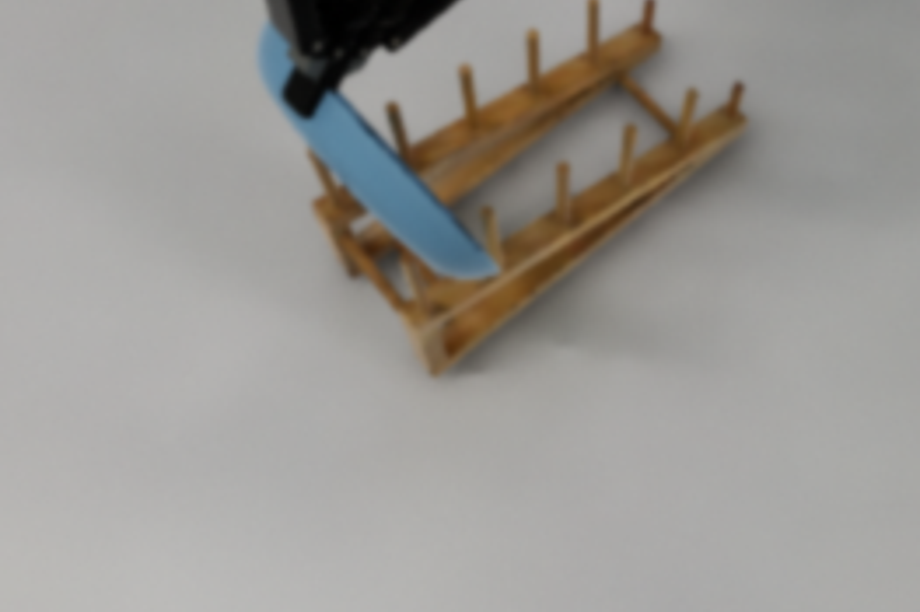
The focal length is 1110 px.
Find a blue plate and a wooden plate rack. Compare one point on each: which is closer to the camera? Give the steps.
Blue plate: pixel (358, 169), depth ≈ 53.3 cm
Wooden plate rack: pixel (470, 162), depth ≈ 82.0 cm
Comparison: 53.3 < 82.0
Closer to the camera: blue plate
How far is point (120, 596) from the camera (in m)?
0.700
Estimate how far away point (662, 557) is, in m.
0.730
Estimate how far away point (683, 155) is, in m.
0.805
